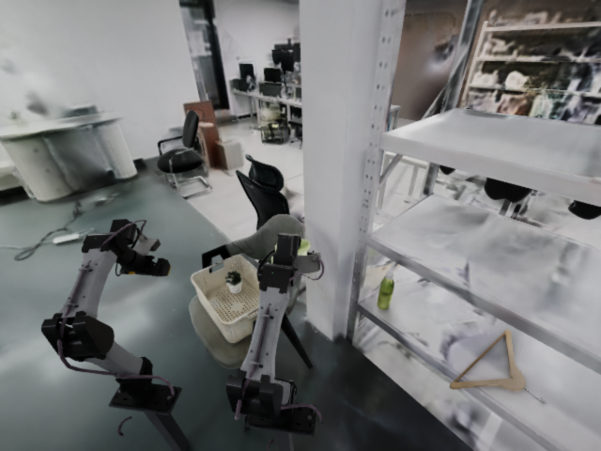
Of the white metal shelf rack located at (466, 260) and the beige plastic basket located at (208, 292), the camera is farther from the beige plastic basket.
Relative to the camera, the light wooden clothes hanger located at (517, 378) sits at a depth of 104 cm.
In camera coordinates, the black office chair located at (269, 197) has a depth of 166 cm.
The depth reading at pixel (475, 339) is 120 cm.
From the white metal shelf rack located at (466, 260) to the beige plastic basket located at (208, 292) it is 112 cm.
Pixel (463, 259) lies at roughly 100 cm from the camera.
